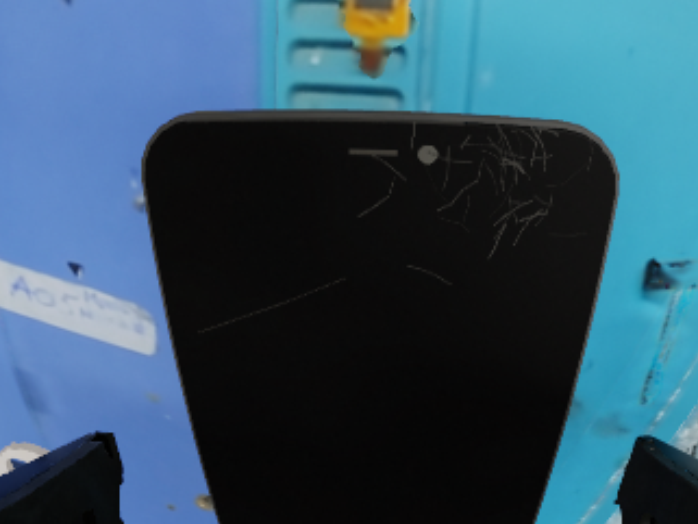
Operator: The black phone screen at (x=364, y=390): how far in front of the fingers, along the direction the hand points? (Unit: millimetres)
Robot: 12 millimeters
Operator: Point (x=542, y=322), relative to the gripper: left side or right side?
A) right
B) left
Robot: A
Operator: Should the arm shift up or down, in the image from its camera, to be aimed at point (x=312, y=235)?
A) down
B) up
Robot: B
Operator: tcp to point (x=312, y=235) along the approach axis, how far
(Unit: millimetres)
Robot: 11 millimeters
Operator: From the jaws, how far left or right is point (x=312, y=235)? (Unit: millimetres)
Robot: left 8 millimeters
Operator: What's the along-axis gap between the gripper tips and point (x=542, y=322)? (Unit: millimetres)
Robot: 10 millimeters
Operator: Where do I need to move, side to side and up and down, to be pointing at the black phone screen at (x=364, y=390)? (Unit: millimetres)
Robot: left 1 millimeter; up 9 millimeters
